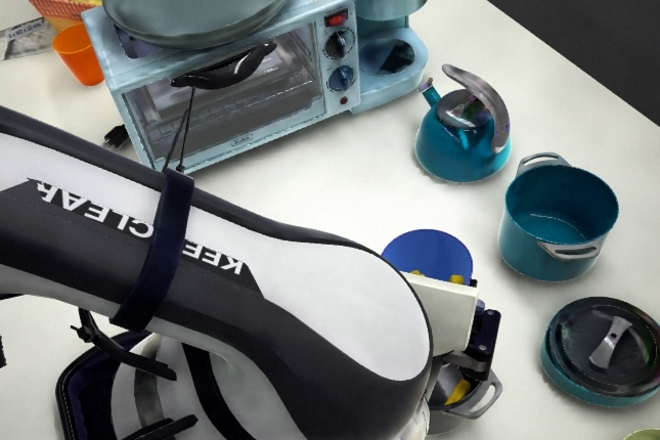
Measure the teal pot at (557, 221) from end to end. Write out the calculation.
True size ≈ 13.4 cm
Opposite edges: (525, 275), (579, 167)
Apparent size = sqrt((579 - 525)^2 + (275 - 167)^2) = 121 px
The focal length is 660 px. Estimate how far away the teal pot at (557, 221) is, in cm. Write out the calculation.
Depth = focal length * true size / apparent size = 660 * 13.4 / 121 = 73.1 cm
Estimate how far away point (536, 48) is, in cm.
98.6
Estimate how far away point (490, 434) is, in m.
0.649
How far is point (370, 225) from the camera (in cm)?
83.3
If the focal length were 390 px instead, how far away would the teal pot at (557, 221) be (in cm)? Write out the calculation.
Depth = focal length * true size / apparent size = 390 * 13.4 / 121 = 43.2 cm
